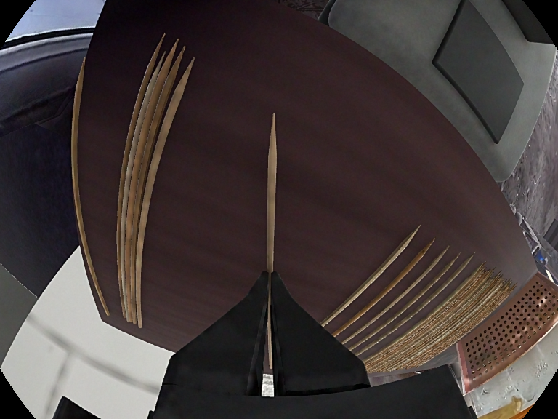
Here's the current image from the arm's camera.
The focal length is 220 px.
From the lens, point x=340, y=18 is about 18.6 centimeters away.
The estimated distance from the bamboo stick at pixel x=152, y=172 to point x=495, y=294 is 38.1 centimeters.
Along the optical axis, the pinkish perforated basket at pixel x=461, y=344 is offset behind the bamboo stick at pixel x=152, y=172 by 15.6 centimeters.
The extra depth of the pointed wooden stick at pixel x=149, y=111 over point x=277, y=412 is 4.7 centimeters.
Of point x=480, y=266 and point x=338, y=18, the one in front from the camera's view is point x=480, y=266.
Point x=456, y=121 lies at roughly 24.1 centimeters from the camera.
